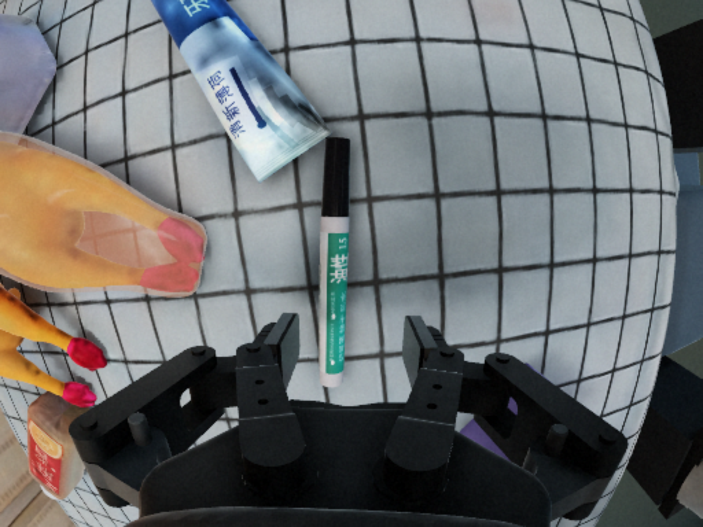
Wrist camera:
In three-dimensional space, how far apart are the pen at pixel column 334, row 375 and the orange rubber chicken at pixel column 18, row 324, in cm? 23 centimeters.
In three-dimensional space, how far apart are pixel column 250, row 43 and pixel column 463, row 39, in cm? 12 centimeters.
In three-dimensional space, how far apart are pixel column 452, row 220 and pixel column 371, row 239, in cm? 5 centimeters.
In three-dimensional space, how far apart are pixel column 280, row 255 and pixel column 331, row 15, in cm? 15 centimeters.
Guess how far the orange rubber chicken at pixel column 18, row 324 is from the lens. Report lengths in cm. 15 centimeters.
Tell me the distance from the viewpoint to pixel column 452, row 220. Report lengths in cm. 19 centimeters.
Depth of the pen at pixel column 334, row 375 from the viewer, in cm? 19 centimeters.
Let me know whether pixel column 463, row 39 is farther from the camera than 7.3 centimeters. Write 1 for yes and 0 for no. 1
